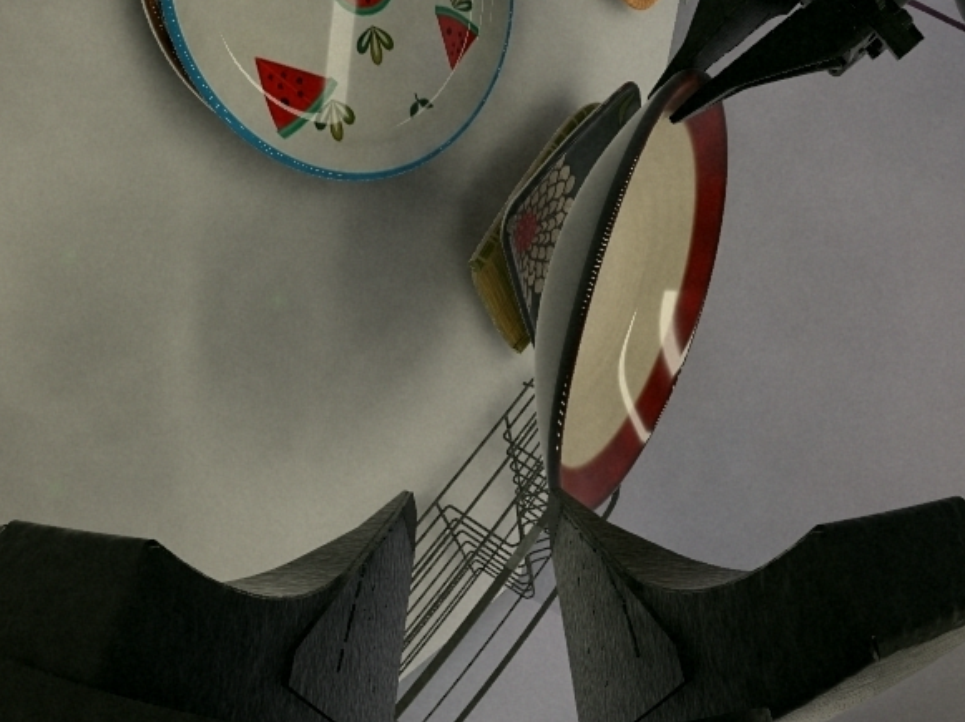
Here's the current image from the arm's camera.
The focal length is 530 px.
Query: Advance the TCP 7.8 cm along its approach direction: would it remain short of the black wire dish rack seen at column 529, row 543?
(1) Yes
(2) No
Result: 1
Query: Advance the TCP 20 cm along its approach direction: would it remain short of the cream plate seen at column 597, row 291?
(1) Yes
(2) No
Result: 2
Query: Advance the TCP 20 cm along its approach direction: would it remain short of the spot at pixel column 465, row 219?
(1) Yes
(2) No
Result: 1
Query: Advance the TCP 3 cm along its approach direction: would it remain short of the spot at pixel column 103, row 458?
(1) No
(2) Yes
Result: 2
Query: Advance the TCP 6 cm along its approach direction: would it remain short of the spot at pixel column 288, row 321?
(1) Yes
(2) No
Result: 1
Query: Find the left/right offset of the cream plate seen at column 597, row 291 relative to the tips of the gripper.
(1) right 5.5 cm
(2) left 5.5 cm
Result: 1
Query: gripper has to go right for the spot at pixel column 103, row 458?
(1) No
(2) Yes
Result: 1
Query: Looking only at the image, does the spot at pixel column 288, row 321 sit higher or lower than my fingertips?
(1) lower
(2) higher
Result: 2
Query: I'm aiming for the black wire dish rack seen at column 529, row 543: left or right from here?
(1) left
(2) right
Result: 2
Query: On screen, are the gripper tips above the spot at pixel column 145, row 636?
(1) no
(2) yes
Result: 2
